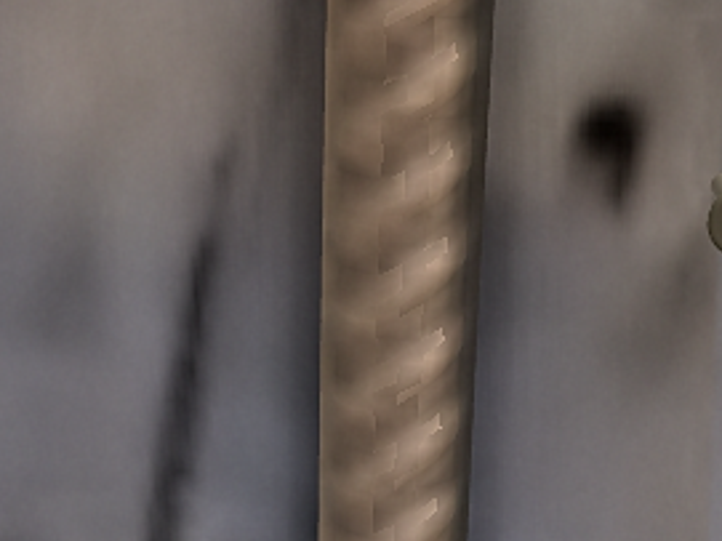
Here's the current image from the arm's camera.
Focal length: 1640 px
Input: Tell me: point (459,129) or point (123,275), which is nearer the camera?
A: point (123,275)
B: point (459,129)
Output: B: point (459,129)
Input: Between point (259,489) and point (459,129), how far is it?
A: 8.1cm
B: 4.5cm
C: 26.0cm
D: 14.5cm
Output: B: 4.5cm
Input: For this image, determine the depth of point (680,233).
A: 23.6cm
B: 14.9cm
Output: B: 14.9cm
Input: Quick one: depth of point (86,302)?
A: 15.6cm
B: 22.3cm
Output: A: 15.6cm
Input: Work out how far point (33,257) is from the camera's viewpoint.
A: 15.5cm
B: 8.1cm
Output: A: 15.5cm
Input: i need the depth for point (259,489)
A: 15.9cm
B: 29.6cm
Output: A: 15.9cm
